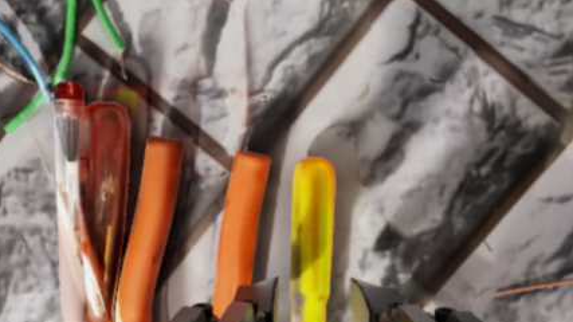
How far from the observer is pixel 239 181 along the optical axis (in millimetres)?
228

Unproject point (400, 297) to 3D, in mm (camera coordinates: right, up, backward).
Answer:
(37, -44, -188)

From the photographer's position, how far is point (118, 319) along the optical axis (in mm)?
234

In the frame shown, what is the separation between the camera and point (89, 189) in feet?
0.74

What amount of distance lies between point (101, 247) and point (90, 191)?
0.076ft

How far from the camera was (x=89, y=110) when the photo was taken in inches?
8.80

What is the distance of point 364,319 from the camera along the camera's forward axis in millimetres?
184

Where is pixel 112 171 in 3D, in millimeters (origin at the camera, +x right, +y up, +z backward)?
(-68, -4, -226)

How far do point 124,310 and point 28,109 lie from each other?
0.09m

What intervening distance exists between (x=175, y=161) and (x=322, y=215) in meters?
0.06

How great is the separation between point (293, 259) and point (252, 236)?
1.9 centimetres

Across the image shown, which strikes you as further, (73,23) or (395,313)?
(73,23)

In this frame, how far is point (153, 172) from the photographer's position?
227mm

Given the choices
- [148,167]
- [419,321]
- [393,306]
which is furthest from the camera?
[148,167]

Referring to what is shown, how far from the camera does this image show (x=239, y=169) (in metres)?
0.23

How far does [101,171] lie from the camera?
22.4 cm

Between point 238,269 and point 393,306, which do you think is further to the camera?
point 238,269
